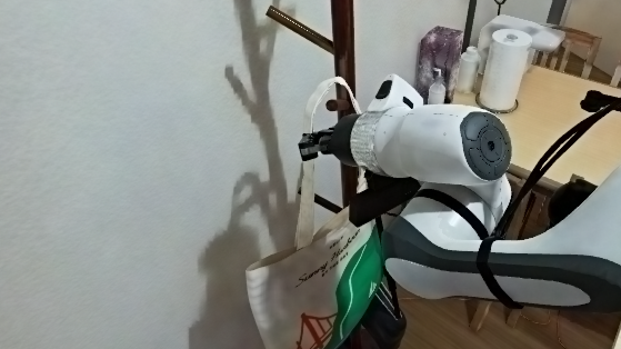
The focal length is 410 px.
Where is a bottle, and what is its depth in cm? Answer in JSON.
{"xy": [472, 57], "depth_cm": 164.6}
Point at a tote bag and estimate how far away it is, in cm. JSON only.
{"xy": [290, 283], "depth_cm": 77.8}
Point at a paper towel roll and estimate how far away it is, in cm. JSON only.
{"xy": [507, 52], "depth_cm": 148.0}
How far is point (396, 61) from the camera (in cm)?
144.3
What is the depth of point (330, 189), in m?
1.374
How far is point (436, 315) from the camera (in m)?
1.791
